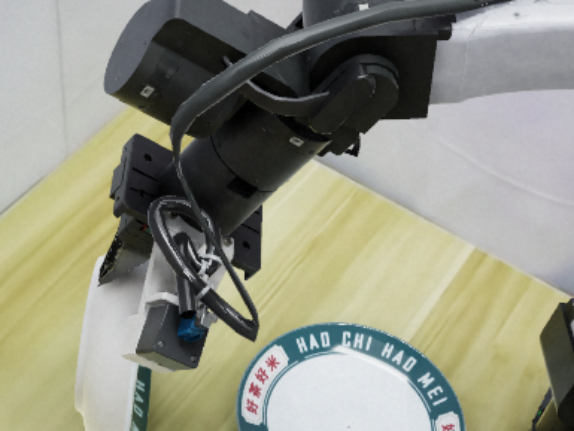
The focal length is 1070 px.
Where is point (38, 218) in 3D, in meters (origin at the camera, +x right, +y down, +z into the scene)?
(-0.234, 0.003, 1.000)

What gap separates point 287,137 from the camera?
58.9 centimetres

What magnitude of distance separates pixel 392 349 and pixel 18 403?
0.318 metres

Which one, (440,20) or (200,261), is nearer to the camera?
(440,20)

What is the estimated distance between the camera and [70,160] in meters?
1.058

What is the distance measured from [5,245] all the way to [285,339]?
27.3 centimetres

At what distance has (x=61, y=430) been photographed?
0.854m

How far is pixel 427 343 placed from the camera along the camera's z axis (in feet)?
3.183

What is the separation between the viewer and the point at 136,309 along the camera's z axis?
0.688 m

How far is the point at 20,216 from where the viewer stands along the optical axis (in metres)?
0.998

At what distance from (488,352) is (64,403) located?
0.377 metres

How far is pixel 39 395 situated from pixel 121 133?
32.3cm

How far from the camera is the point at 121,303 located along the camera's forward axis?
27.40 inches

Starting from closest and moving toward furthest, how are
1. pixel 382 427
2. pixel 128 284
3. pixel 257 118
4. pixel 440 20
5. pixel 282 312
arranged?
pixel 440 20 → pixel 257 118 → pixel 128 284 → pixel 382 427 → pixel 282 312

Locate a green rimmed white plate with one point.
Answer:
(385,424)

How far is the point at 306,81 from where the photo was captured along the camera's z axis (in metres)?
0.582

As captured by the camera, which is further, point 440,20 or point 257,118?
point 257,118

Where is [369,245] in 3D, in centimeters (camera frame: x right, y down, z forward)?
(7.9, 2.9, 104.1)
